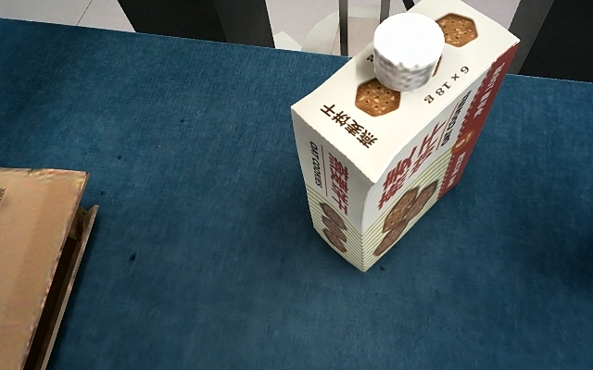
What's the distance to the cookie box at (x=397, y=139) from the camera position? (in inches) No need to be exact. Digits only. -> 7
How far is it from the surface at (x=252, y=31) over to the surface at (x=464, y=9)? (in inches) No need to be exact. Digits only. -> 20
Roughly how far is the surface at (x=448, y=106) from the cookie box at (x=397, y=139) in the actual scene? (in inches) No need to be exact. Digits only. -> 1
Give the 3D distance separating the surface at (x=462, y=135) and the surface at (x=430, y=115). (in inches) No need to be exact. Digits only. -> 3
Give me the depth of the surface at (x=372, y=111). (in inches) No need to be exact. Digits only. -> 8
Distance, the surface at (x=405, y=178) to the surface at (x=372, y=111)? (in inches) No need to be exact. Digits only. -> 2
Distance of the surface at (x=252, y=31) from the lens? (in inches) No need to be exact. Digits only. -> 27
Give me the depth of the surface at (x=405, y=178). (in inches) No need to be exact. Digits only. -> 9
